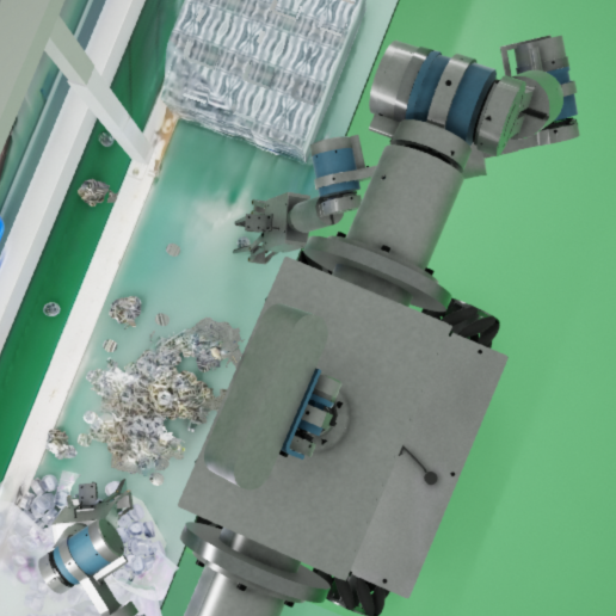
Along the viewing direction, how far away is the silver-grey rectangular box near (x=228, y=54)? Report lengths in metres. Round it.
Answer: 1.8m
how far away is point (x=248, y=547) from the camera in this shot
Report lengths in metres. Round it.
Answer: 1.1m
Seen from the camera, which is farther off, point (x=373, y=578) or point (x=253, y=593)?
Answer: Point (x=373, y=578)
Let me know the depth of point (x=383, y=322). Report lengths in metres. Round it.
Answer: 1.1m
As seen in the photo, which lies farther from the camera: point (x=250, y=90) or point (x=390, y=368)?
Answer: Point (x=250, y=90)
